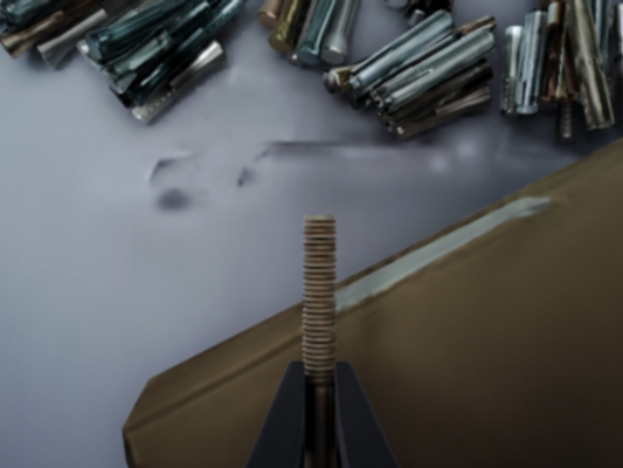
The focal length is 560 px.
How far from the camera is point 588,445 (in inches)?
6.17

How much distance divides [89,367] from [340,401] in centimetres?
14.3

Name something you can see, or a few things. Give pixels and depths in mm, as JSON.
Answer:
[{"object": "metal cylinder", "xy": [417, 38], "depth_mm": 219}, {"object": "bolt", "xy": [9, 43], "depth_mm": 223}]

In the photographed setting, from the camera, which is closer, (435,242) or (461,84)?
(435,242)

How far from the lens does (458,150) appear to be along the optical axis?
23.4 cm

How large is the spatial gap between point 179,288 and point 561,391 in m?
0.139

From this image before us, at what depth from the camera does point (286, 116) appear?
23.7cm

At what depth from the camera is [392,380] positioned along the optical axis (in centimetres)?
16.1

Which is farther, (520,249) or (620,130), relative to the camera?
(620,130)

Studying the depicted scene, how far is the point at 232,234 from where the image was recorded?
22.6 cm

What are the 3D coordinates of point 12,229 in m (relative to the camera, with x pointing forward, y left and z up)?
(0.226, 0.120, 0.002)

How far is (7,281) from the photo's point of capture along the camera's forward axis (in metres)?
0.222

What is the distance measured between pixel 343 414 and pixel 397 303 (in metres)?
0.068

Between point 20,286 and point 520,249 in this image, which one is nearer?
point 520,249

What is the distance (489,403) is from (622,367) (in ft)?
0.132

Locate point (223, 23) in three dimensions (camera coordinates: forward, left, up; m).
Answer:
(0.240, 0.037, 0.089)

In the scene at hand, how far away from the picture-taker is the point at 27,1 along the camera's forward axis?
0.733 ft

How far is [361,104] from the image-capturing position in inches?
9.01
